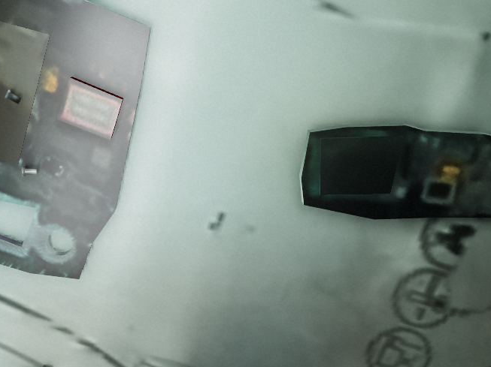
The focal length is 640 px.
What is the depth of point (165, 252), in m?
0.167
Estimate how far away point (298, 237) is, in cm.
16.6
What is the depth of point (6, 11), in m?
0.144
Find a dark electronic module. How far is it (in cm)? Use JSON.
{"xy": [437, 184], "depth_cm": 15.6}
